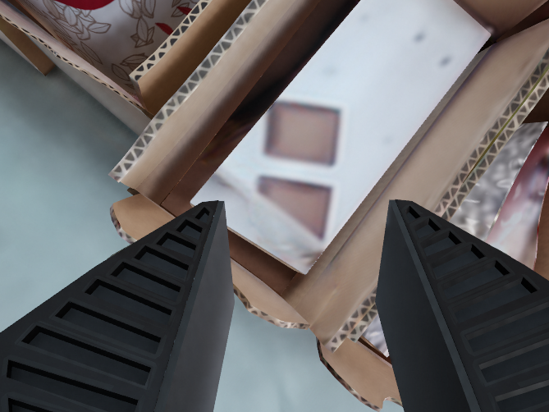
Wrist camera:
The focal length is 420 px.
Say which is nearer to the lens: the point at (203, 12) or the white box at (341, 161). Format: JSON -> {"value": "point at (203, 12)"}
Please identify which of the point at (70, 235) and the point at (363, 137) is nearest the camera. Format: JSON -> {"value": "point at (363, 137)"}
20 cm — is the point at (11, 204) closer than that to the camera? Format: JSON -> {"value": false}
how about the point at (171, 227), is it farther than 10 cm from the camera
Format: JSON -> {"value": false}
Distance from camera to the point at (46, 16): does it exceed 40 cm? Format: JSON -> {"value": false}
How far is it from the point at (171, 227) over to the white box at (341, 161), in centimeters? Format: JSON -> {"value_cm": 16.6}
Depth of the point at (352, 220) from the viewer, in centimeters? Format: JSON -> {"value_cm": 25.2}
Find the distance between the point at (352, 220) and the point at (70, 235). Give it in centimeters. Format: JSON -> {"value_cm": 23.2}
